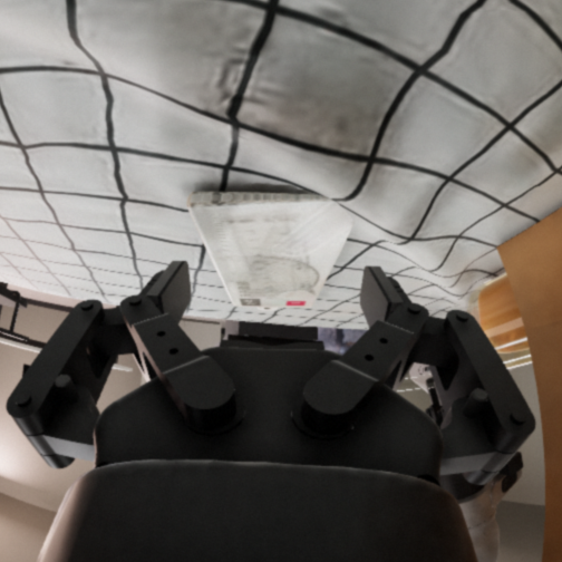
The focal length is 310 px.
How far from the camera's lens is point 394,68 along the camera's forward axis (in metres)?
0.07

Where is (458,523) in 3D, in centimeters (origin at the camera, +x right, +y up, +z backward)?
(2.4, -3.4, -2.8)

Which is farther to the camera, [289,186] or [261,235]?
[261,235]

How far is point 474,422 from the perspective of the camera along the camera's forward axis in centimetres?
6.7

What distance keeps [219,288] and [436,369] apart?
19.7cm

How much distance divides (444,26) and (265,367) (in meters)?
0.11

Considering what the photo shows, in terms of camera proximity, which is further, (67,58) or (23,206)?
(23,206)

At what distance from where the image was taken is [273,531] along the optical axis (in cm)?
2.2

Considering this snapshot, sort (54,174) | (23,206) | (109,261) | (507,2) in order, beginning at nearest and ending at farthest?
1. (507,2)
2. (54,174)
3. (23,206)
4. (109,261)

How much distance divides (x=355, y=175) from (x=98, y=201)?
12.4cm

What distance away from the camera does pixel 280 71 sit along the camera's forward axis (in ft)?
0.23

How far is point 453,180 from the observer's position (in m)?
0.12

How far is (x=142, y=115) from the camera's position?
8.8 centimetres

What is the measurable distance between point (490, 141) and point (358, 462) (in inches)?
4.67

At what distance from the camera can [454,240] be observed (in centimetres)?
16.8

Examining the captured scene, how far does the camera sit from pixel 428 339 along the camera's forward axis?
0.10m

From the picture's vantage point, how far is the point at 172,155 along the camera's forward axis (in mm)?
110

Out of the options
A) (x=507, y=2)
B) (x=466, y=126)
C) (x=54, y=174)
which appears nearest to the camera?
(x=507, y=2)

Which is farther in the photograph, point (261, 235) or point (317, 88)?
point (261, 235)

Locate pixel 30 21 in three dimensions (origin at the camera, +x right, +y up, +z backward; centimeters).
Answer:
(-6.2, 6.2, -3.8)

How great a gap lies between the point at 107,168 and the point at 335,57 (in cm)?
10.2

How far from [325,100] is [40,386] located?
11.4 cm

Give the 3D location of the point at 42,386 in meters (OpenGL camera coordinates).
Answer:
(-0.062, -0.030, -0.062)
